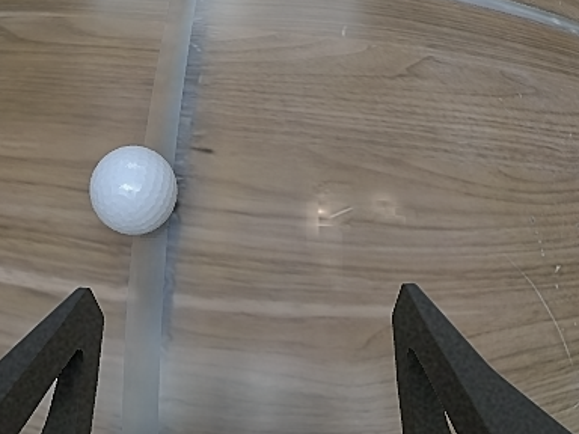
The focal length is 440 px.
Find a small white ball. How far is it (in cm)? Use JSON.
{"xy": [137, 174], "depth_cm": 18.3}
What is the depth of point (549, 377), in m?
0.210
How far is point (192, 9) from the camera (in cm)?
27.5
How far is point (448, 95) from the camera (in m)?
0.277
